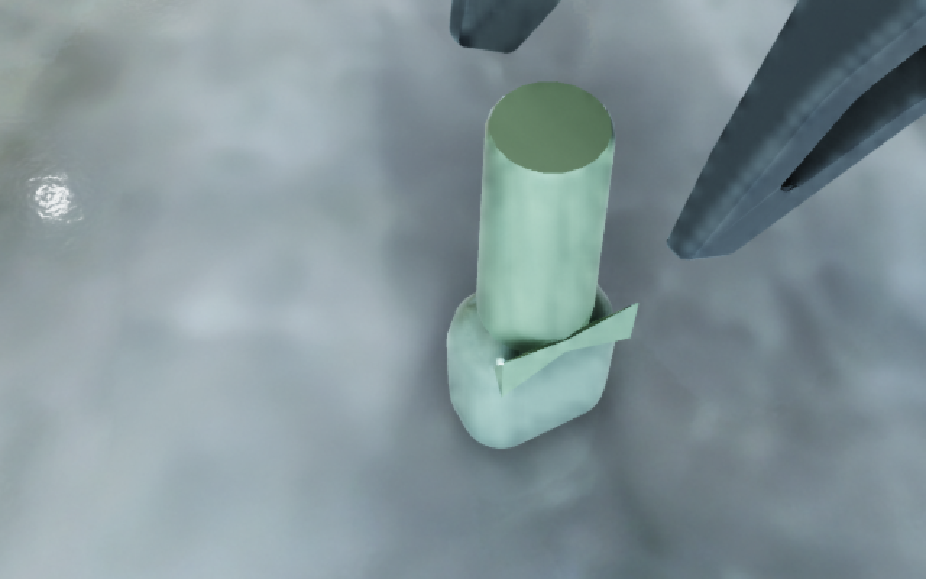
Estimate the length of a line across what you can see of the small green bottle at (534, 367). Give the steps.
Real size ≈ 3.0 cm
Endpoints: (448, 373), (610, 362)
Apparent size = √((610 − 448)² + (373 − 362)²) = 162 px
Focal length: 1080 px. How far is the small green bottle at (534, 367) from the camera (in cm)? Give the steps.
Distance = focal length × real size / apparent size = 1080 × 3.0 / 162 = 20.0 cm
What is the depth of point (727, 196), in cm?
13.2
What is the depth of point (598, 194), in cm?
15.5
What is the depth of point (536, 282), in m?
0.168
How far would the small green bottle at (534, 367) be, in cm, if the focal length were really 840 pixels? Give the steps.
Distance = focal length × real size / apparent size = 840 × 3.0 / 162 = 15.6 cm
